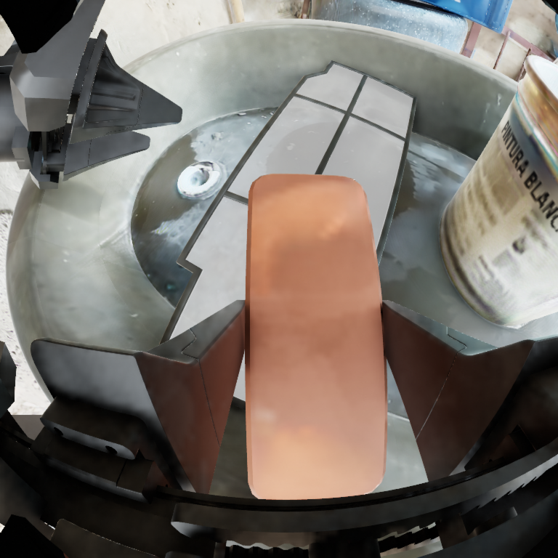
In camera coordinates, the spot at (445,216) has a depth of 239 mm.
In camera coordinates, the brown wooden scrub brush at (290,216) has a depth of 111 mm.
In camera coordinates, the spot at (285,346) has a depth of 97 mm.
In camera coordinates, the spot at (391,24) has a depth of 478 mm.
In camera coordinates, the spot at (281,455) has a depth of 85 mm.
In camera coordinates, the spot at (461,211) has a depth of 197 mm.
